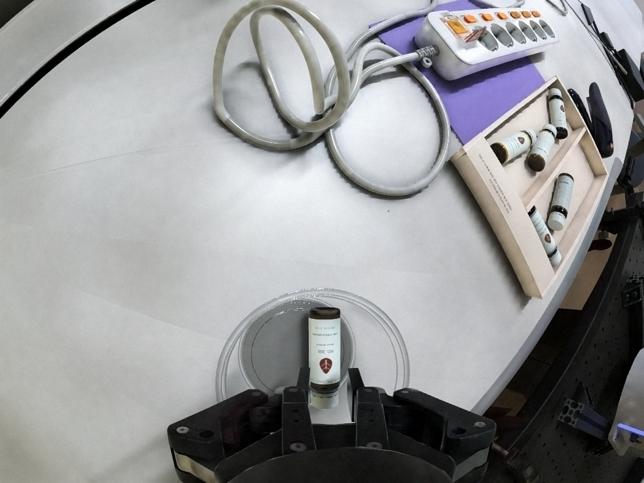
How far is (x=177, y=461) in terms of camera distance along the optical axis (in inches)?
3.59

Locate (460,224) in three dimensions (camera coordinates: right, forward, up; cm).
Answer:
(13.5, 28.0, 1.7)

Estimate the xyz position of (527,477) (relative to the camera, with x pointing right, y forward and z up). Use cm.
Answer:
(22.7, 21.5, -26.1)

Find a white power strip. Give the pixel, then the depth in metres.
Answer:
(497, 43), 0.272 metres

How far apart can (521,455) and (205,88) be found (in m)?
0.49

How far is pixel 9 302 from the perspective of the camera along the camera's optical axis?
0.570ft

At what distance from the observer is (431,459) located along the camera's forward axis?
83 mm

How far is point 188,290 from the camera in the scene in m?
0.22

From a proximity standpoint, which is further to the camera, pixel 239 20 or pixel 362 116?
pixel 362 116

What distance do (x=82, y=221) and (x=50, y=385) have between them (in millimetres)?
155

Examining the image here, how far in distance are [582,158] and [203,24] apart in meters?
0.54

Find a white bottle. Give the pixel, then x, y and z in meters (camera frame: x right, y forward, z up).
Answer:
(327,317), at (0.004, 0.215, -0.054)

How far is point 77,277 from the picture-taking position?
19.6cm

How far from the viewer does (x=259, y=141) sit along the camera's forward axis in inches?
9.25

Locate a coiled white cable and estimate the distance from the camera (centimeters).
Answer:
(324, 124), 21.3 centimeters

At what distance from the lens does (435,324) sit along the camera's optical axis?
266mm

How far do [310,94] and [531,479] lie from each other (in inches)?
18.74

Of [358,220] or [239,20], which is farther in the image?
[358,220]

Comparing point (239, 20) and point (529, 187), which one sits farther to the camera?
point (529, 187)

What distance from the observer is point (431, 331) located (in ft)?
0.87
